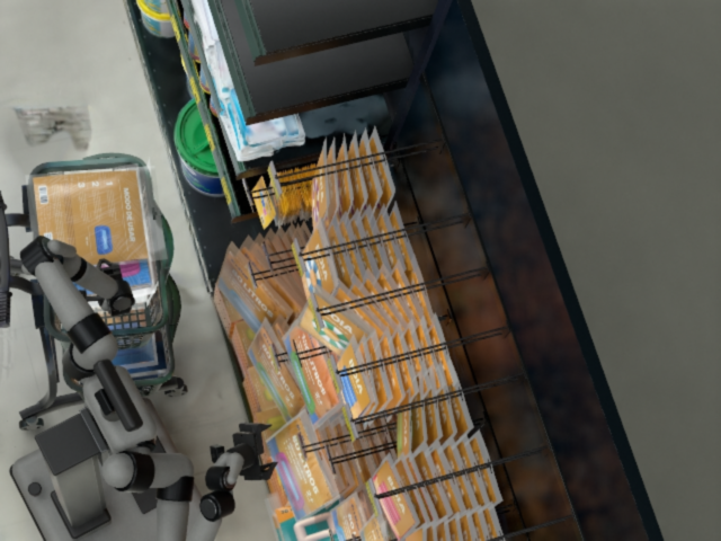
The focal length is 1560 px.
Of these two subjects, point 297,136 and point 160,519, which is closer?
point 160,519

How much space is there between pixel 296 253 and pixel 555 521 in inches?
32.48

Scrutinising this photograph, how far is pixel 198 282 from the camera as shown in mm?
5194

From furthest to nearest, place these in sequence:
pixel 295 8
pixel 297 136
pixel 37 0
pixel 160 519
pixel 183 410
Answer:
1. pixel 37 0
2. pixel 183 410
3. pixel 297 136
4. pixel 160 519
5. pixel 295 8

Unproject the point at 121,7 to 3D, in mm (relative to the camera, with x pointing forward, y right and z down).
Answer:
(5453, -834, -917)

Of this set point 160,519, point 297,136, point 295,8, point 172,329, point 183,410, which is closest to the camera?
point 295,8

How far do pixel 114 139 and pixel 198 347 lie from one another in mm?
782

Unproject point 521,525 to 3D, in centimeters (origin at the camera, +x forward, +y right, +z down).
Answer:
(386.6, 39.7, 63.1)

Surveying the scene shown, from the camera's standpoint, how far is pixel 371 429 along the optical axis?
14.203ft

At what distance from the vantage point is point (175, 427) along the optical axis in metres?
5.04

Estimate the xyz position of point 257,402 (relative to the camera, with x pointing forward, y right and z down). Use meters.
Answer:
(4.739, -0.312, 0.401)

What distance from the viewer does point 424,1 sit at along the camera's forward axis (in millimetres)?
3476

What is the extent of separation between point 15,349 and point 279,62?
1.75m

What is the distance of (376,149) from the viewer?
3716 mm

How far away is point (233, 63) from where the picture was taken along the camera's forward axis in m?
3.74

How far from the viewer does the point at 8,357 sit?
16.529 feet

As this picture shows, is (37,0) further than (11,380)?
Yes

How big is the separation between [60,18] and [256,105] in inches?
75.90

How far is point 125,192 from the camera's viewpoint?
167.49 inches

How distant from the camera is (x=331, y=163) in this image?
3587mm

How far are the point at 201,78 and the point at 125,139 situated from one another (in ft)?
3.11

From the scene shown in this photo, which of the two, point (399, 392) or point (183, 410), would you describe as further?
point (183, 410)

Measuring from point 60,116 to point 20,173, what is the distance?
241mm
